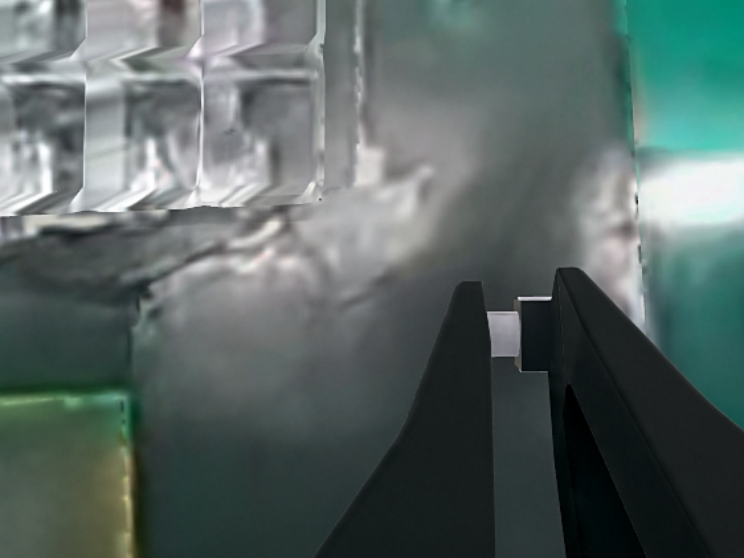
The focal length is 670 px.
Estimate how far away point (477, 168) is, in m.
0.116
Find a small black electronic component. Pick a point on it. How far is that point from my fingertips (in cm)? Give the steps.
Where the fingertips would meet: at (514, 308), depth ≈ 9.2 cm
Small black electronic component: at (532, 316), depth ≈ 9.1 cm
Forward = object depth - fingertip depth = 9.1 - 9.2 = -0.1 cm
Right of the fingertips ≈ 0.2 cm
Down from the fingertips ≈ 0.1 cm
Straight-line distance = √(forward² + right² + down²) = √((-0.1)² + 0.2² + 0.1²) = 0.2 cm
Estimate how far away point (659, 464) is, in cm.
4.9
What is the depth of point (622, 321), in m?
0.071
